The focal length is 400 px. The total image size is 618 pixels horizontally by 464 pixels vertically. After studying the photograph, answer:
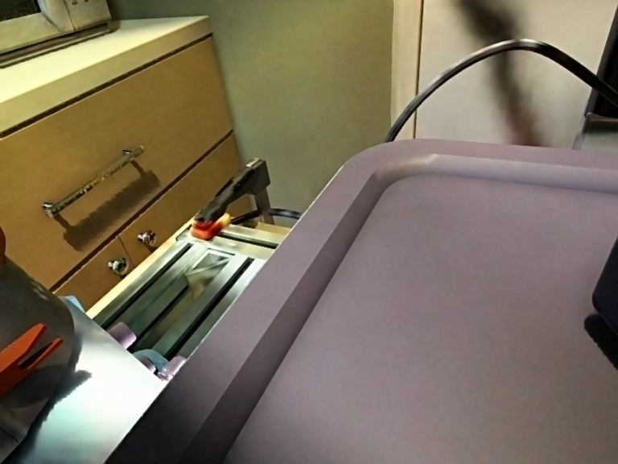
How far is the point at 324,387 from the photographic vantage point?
0.088 metres

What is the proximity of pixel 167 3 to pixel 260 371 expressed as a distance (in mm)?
970

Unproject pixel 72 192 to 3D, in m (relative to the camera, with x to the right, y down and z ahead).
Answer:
(-0.339, -0.057, 0.569)

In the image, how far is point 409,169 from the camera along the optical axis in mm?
155

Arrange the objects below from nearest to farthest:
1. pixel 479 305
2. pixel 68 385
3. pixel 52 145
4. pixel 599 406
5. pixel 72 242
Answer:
pixel 599 406 → pixel 479 305 → pixel 68 385 → pixel 52 145 → pixel 72 242

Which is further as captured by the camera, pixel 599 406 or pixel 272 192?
pixel 272 192

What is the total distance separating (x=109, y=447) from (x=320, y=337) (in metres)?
0.104

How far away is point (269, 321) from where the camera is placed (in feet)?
0.321

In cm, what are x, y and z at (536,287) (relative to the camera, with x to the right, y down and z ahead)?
(5.9, 1.4, 10.3)

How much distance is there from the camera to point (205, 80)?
2.810ft

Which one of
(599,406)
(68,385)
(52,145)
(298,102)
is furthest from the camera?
(298,102)

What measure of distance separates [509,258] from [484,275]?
0.011 m

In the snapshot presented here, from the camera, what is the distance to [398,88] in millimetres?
779

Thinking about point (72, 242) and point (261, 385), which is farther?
point (72, 242)

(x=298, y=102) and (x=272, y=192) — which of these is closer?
(x=298, y=102)

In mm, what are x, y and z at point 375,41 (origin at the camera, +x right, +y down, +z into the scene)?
(126, -362, 754)

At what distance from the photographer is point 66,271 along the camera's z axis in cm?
60.3

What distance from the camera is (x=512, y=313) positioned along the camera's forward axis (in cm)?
9.8

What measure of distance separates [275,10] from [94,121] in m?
0.413

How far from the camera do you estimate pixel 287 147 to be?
38.28 inches

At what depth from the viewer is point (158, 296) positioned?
0.346 meters

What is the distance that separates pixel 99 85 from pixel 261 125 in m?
0.407

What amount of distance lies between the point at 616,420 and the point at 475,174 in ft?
0.304
